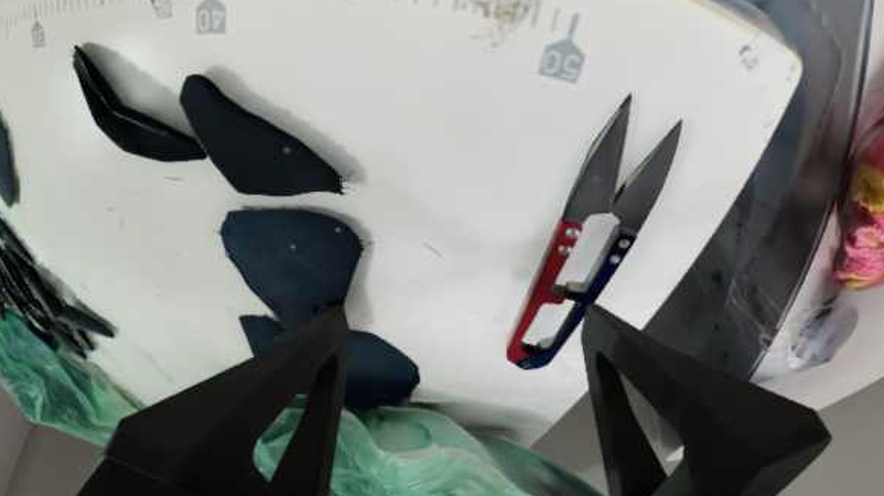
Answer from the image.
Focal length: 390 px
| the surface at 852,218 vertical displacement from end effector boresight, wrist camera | 2.8 cm up |
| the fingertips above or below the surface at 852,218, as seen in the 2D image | below |
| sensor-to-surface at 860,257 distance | 12.6 cm |
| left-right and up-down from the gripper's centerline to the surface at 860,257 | 19.9 cm right, 0.7 cm up |
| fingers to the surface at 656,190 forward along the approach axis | 1.7 cm |
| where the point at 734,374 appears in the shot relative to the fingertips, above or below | below |
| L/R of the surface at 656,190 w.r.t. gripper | right |
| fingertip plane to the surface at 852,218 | 1.4 cm |
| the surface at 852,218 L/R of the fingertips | right |
